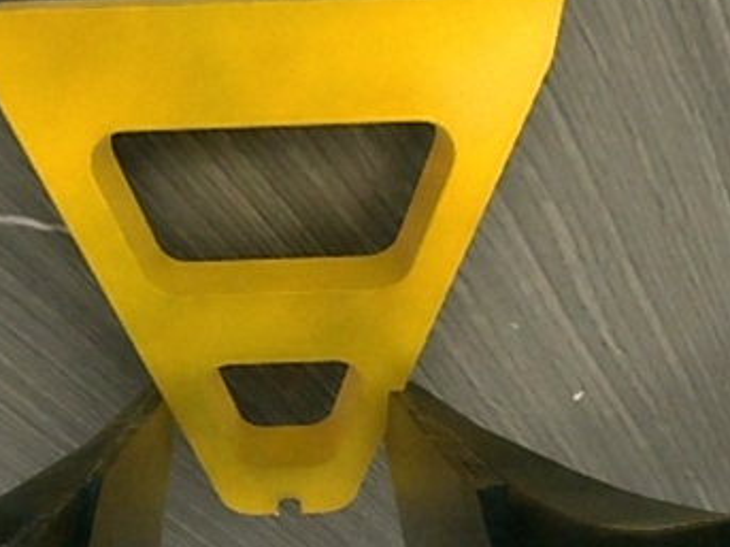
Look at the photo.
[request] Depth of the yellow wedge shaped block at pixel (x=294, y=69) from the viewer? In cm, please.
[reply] roughly 9.8 cm
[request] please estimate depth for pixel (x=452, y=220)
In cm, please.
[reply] roughly 11.6 cm
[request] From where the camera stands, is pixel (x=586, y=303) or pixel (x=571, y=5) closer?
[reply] pixel (x=571, y=5)
